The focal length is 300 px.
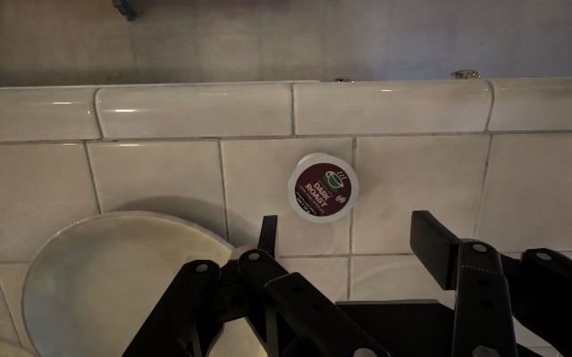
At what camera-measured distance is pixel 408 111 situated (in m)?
0.239

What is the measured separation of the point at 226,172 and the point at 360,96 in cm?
12.6

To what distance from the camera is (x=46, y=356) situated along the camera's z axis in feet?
0.903

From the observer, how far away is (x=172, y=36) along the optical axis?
41.80 inches

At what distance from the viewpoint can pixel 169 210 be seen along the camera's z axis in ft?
0.876

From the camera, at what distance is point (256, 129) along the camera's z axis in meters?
0.246

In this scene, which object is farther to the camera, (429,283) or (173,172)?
(429,283)

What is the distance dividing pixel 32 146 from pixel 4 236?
0.309ft

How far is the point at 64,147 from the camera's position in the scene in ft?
0.823

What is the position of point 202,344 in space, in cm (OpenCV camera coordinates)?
(-2.8, 5.6, 10.2)

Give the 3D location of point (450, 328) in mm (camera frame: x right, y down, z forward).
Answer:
(43, 39, 79)

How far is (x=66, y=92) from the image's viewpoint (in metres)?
0.241

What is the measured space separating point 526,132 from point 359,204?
14.7cm

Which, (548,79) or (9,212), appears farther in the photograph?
(9,212)

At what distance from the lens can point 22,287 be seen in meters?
0.250

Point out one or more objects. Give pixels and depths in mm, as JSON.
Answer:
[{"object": "small cup", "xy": [321, 178], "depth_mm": 210}]

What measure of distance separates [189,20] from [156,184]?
98.8 centimetres

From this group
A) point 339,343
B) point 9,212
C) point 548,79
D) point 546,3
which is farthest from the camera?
point 546,3
